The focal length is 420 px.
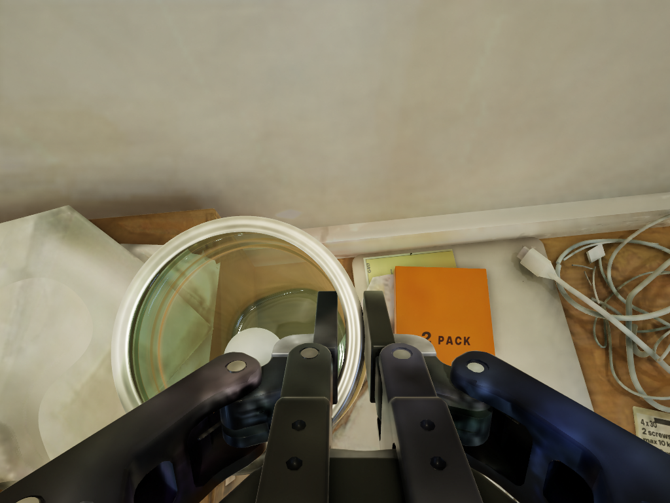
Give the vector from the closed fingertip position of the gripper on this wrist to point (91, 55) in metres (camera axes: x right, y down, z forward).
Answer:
(-0.129, -0.124, 0.054)

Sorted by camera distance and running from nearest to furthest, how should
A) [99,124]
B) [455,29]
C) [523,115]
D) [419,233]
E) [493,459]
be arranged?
[493,459], [455,29], [99,124], [523,115], [419,233]

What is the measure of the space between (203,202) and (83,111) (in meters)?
0.13

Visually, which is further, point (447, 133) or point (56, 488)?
point (447, 133)

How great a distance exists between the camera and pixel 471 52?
236 millimetres

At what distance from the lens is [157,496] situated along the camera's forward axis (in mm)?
93

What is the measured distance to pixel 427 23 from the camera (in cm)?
21.4

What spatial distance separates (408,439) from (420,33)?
20.8 cm

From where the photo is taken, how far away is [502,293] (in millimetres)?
447

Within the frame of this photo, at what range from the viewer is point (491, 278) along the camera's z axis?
17.84 inches

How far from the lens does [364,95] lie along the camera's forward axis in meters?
0.26

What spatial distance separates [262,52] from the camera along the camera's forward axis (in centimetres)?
22.1

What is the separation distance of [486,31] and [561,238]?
1.098 feet

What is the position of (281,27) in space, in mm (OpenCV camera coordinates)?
(-26, -111, 208)

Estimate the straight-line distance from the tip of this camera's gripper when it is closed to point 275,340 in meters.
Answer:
0.12

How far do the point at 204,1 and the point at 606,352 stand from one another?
0.48 meters

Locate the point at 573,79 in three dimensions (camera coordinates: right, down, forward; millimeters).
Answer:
(151, -109, 265)

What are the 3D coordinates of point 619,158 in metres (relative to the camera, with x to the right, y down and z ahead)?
(0.248, -0.081, 0.364)

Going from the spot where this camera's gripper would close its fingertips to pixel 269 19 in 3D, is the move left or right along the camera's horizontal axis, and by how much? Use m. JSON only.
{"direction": "left", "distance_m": 0.037}

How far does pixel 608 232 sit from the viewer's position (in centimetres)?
48.6

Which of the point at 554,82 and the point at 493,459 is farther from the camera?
the point at 554,82

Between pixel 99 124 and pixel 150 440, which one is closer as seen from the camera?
pixel 150 440

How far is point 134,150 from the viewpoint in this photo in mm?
286

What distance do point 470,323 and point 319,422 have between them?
0.36 m

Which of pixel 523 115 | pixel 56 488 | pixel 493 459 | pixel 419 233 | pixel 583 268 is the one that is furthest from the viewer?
pixel 583 268

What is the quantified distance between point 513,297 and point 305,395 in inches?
15.80

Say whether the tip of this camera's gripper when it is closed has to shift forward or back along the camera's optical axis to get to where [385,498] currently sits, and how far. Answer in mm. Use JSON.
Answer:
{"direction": "back", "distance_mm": 84}
